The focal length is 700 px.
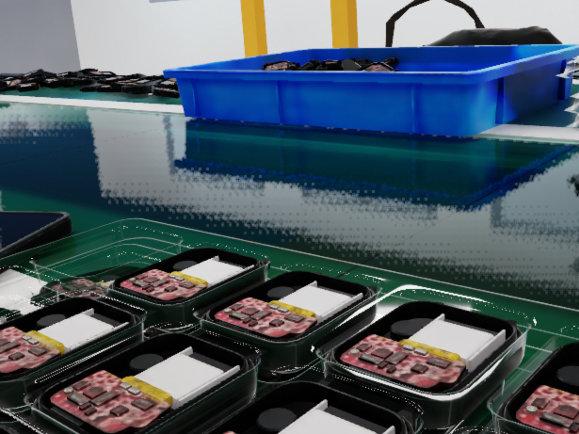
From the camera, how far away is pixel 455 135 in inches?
22.53

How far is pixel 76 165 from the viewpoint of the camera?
0.58m

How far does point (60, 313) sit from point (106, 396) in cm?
6.4

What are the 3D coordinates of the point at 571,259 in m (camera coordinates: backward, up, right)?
(-0.310, -0.019, 0.125)

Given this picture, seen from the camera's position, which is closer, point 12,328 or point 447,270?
point 12,328

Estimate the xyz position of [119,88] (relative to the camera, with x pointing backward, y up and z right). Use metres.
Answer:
(-1.048, 0.191, -0.254)

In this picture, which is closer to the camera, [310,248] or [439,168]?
[310,248]

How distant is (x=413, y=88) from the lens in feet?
1.89

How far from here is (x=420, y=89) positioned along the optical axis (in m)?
0.58

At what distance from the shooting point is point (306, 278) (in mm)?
227

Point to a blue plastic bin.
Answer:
[478, 80]

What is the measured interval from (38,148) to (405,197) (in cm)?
40.1

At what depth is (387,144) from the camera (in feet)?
1.89

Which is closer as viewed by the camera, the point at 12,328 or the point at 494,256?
the point at 12,328

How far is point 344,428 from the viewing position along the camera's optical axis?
5.69 inches

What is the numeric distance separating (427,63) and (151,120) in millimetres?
330

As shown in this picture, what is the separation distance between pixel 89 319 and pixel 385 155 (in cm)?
36.4

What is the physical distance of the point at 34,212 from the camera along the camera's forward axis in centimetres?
40.4
